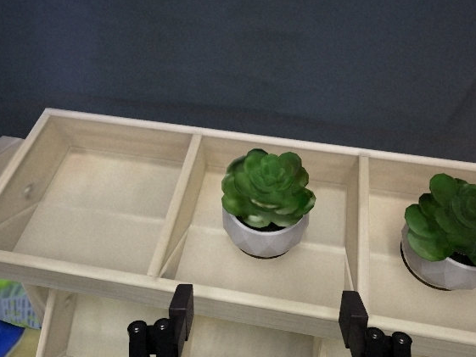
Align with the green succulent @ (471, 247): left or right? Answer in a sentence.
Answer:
The side of the gripper that the green succulent @ (471, 247) is on is the right.
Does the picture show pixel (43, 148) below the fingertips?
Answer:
No.
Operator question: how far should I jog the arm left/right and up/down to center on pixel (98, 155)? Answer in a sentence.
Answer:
Pointing the fingers straight at pixel (98, 155) calls for a shift of 15.0 cm to the left and 1.4 cm up.
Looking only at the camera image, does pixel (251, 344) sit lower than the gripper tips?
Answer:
Yes.
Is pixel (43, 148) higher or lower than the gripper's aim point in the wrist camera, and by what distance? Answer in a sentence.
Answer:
The TCP, moving up or down in the tool frame to center on pixel (43, 148), needs to go 2.9 cm up.
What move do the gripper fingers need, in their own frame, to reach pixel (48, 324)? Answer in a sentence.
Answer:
Your fingertips get to pixel (48, 324) if you move the hand 20.2 cm to the left, 14.0 cm down and 12.9 cm forward.
